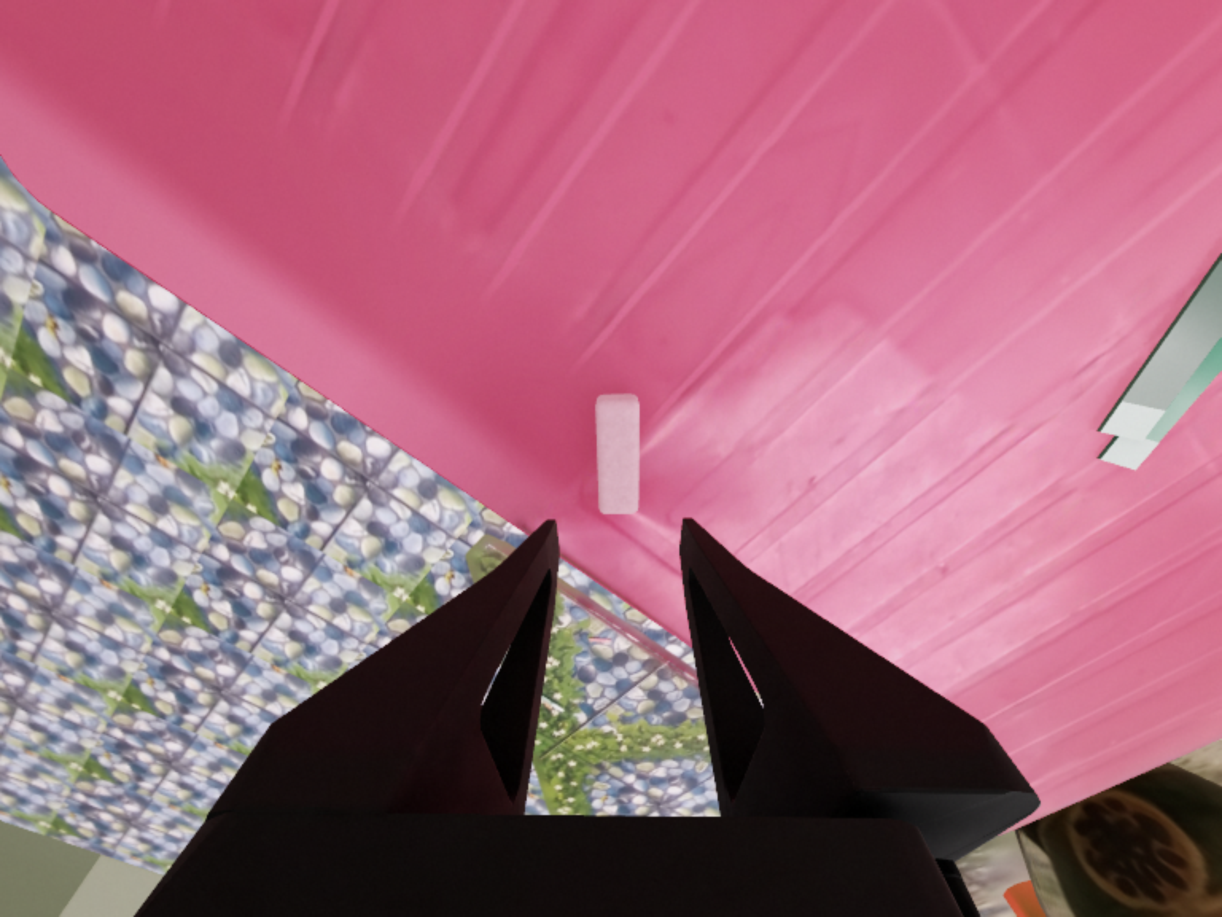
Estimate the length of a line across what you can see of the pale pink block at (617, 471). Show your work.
Real span: about 5.0 cm
Endpoints: (617, 394), (617, 514)
Span in the image = 514 - 394 = 120 px
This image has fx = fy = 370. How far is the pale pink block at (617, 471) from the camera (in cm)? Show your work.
Distance from the camera = focal length * real span / span in the image = 370 * 5.0 / 120 = 15.4 cm
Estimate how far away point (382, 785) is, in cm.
3.7
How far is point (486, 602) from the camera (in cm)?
6.7
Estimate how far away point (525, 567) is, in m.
0.081
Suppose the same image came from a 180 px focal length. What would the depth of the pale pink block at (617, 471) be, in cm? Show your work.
Distance from the camera = focal length * real span / span in the image = 180 * 5.0 / 120 = 7.5 cm
